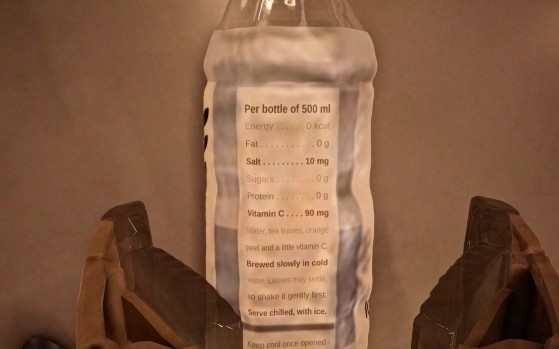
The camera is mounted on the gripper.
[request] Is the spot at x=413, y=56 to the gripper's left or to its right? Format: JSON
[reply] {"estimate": "right"}
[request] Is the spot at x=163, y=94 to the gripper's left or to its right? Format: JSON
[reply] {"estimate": "left"}
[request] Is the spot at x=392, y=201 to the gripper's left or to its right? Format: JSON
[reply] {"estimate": "right"}
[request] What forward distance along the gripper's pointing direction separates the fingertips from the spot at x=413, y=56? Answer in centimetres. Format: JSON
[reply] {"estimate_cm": 7.2}
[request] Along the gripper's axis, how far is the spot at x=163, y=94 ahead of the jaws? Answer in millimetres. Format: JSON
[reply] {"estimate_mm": 47}
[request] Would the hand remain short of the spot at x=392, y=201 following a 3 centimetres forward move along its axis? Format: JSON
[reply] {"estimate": true}
